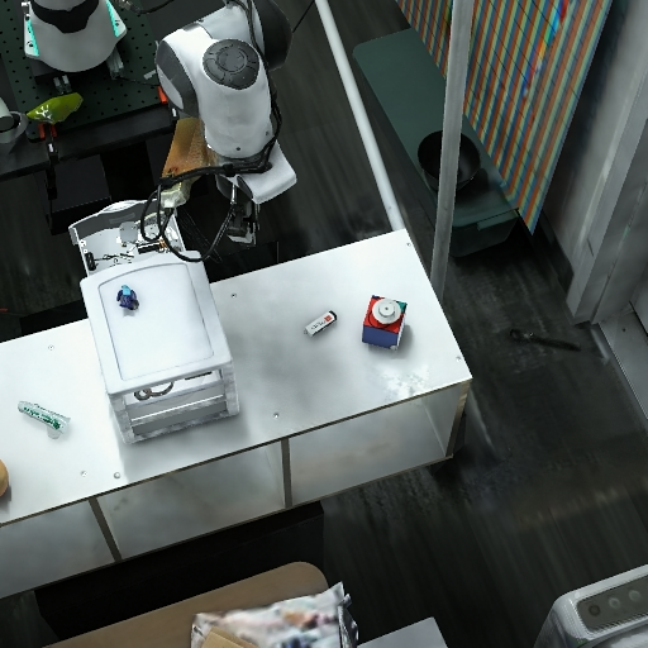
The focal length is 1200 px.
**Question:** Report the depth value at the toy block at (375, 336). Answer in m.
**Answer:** 1.86 m

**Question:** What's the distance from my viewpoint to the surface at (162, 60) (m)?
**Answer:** 1.51 m

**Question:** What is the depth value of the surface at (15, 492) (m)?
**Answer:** 1.77 m

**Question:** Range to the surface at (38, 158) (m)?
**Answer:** 2.14 m

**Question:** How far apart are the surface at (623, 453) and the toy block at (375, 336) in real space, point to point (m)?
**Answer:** 1.08 m

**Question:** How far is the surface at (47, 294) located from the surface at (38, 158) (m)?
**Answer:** 0.82 m

